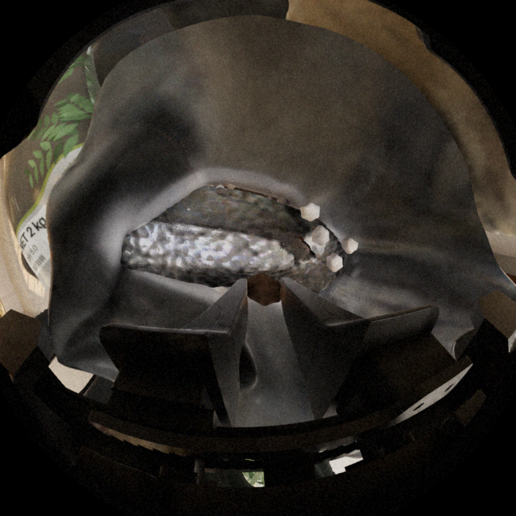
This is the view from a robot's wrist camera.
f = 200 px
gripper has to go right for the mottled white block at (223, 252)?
nope
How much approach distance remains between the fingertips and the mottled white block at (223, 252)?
around 24 mm
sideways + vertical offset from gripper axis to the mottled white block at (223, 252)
left 23 mm and up 12 mm
